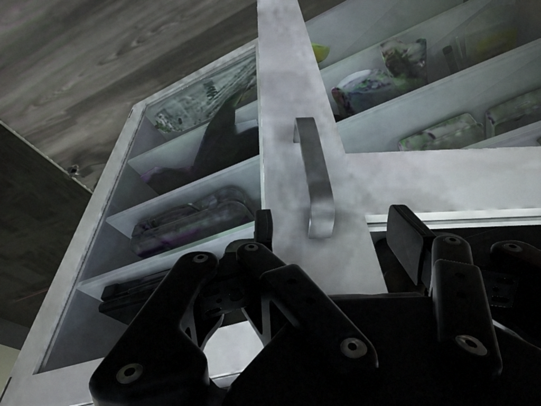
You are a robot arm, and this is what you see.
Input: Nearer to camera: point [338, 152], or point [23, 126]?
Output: point [338, 152]
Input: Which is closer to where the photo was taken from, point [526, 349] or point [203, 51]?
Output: point [526, 349]
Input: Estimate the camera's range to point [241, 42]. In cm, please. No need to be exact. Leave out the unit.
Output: 126
